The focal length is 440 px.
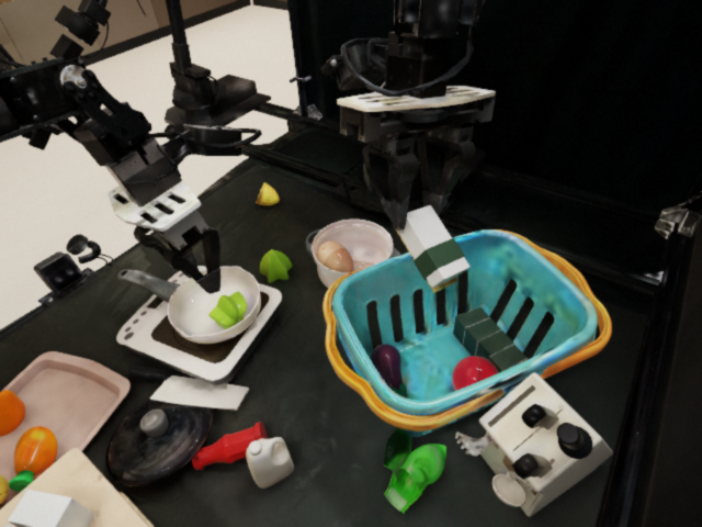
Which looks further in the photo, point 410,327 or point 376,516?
point 410,327

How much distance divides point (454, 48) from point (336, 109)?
286 mm

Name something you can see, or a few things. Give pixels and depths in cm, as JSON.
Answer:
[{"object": "toy cleaver", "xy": [187, 389], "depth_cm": 51.6}, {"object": "black toy pot lid", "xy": [136, 450], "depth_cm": 45.7}]

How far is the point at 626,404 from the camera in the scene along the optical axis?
19.33 inches

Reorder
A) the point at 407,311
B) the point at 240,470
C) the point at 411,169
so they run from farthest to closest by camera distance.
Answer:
the point at 407,311, the point at 240,470, the point at 411,169

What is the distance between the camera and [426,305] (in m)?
0.545

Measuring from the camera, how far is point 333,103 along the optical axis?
95.6 centimetres

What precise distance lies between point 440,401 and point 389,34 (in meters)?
0.306

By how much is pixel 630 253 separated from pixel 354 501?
545 mm

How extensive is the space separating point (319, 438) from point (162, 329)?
0.796 feet

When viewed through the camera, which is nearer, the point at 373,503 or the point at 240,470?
the point at 373,503

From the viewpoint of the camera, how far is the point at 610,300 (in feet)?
1.989

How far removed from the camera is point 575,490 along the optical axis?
0.435m

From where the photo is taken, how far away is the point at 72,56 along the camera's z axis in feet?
2.490

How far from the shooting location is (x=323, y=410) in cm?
50.7

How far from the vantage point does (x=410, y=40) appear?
342mm

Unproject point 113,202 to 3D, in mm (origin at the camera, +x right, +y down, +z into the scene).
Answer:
(-239, -61, 442)

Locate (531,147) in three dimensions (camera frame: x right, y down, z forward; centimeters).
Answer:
(31.7, -20.4, 77.2)
